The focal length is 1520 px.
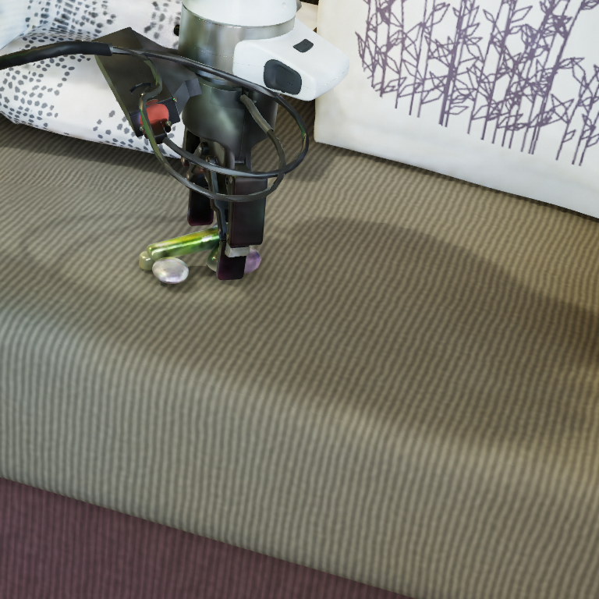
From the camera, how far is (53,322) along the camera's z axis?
1190 millimetres

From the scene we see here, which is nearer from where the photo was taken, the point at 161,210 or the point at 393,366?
the point at 393,366

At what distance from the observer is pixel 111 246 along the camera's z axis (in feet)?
4.298

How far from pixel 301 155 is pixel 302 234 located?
0.878 ft

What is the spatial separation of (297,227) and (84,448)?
302 mm

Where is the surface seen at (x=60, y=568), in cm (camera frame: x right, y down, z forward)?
(-20.2, 22.7, 129.0)

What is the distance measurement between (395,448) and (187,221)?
34.7 cm

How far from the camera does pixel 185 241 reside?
1273 millimetres

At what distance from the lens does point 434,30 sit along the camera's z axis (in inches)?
57.15

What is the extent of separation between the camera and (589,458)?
1.114 metres

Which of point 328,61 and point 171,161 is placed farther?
point 171,161

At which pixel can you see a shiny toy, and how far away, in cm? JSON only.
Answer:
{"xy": [164, 271], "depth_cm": 125.1}

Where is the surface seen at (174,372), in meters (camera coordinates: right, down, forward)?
(-0.095, 0.056, 1.161)

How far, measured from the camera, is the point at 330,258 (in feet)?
4.385

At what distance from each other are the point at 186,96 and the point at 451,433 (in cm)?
32.1

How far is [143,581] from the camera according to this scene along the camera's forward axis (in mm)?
1269

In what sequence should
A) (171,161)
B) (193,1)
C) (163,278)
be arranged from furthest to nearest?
(171,161)
(163,278)
(193,1)

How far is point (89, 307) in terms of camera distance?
121.6 centimetres
